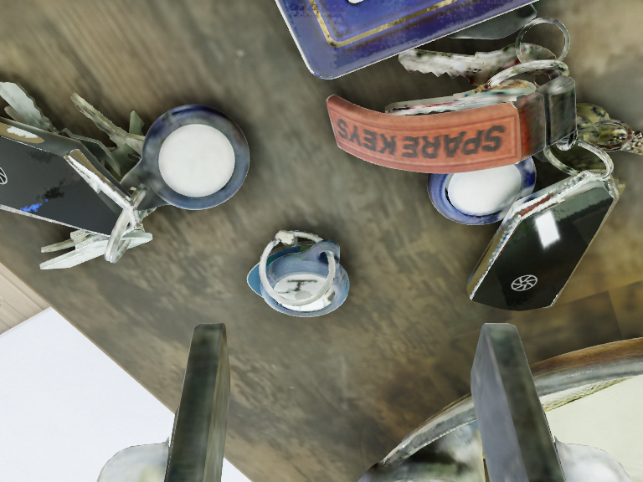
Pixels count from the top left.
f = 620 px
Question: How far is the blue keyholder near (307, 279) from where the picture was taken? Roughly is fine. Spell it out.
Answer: Ten inches

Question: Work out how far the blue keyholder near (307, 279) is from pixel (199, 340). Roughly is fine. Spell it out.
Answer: Five inches

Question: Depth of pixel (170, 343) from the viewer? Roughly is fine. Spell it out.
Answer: Twelve inches

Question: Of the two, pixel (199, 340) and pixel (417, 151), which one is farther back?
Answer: Pixel (417, 151)

